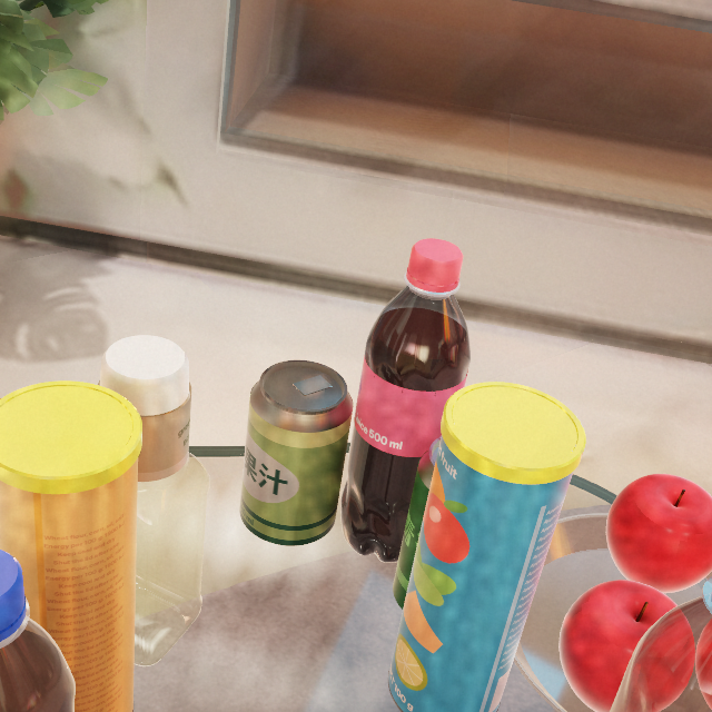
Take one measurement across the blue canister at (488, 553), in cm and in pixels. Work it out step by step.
Real span ≈ 6.6 cm
Endpoints: (418, 539), (543, 565)
Apparent span = √((543 − 418)² + (565 − 539)²) = 128 px
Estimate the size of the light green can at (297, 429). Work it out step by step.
Real span ≈ 12.4 cm
Endpoints: (279, 544), (308, 360)
Apparent span = √((308 − 279)² + (544 − 360)²) = 186 px
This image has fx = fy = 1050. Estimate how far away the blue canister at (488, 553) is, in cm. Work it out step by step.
Depth = focal length × real span ÷ apparent span = 1050 × 6.6 ÷ 128 = 54.1 cm
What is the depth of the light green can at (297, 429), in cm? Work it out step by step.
Depth = focal length × real span ÷ apparent span = 1050 × 12.4 ÷ 186 = 70.0 cm
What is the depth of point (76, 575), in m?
0.480
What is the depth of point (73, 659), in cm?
51.0
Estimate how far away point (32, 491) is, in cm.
44.7
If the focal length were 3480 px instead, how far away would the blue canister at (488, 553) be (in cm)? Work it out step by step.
Depth = focal length × real span ÷ apparent span = 3480 × 6.6 ÷ 128 = 179.4 cm
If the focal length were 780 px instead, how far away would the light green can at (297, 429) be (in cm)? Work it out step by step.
Depth = focal length × real span ÷ apparent span = 780 × 12.4 ÷ 186 = 52.0 cm
